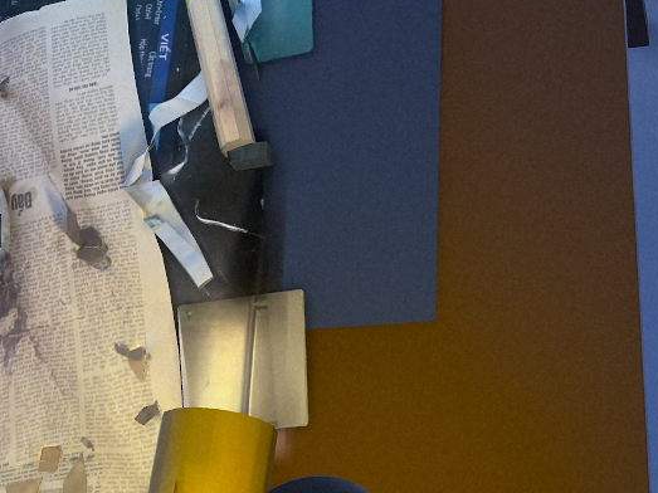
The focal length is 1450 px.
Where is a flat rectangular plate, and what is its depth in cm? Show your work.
Position in the image: (259, 333)
Opposite edges: (181, 365), (305, 357)
Span in the image = √((305 - 181)² + (365 - 357)²) = 124 px
Actual span ≈ 10.2 cm
Depth = focal length · actual span / span in the image = 1450 · 10.2 / 124 = 119.3 cm
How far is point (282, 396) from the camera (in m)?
1.118
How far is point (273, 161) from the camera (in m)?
1.217
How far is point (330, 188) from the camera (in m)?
1.193
